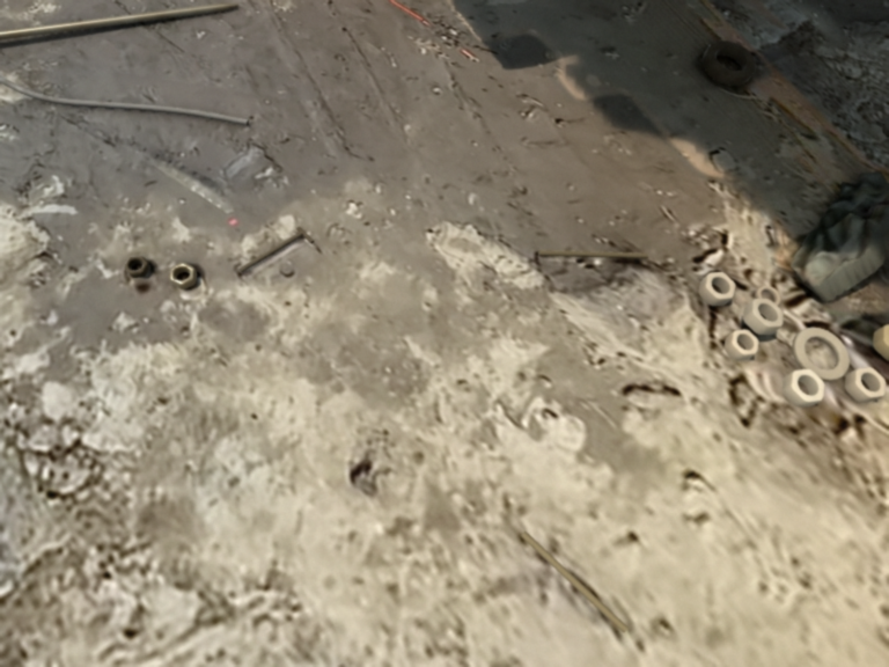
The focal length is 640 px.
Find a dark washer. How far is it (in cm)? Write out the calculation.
Pixel: (736, 50)
Endpoints: (707, 48), (750, 77)
Apparent size = √((750 − 707)² + (77 − 48)²) = 52 px
True size ≈ 5.3 cm
Distance = focal length × true size ÷ apparent size = 640 × 5.3 ÷ 52 = 65.2 cm
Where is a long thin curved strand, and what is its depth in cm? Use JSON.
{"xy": [169, 108], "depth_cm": 55.5}
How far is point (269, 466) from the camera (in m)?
0.443
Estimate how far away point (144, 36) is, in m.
0.594
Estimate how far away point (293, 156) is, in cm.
55.7
